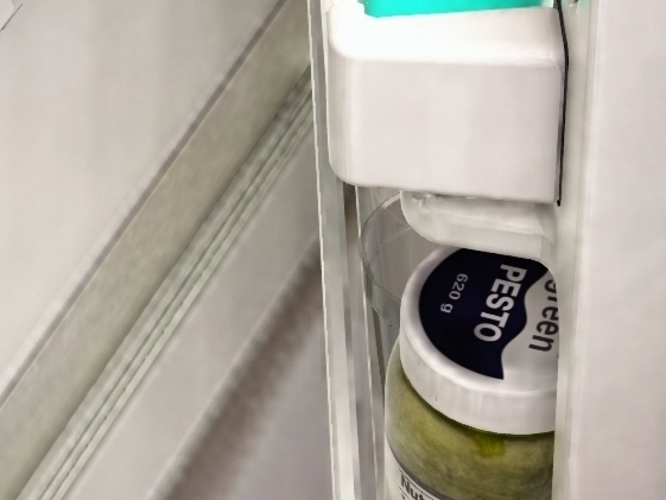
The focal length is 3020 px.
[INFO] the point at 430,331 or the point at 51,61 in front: point at 430,331
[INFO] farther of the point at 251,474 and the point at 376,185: point at 251,474
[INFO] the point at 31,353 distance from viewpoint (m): 1.20
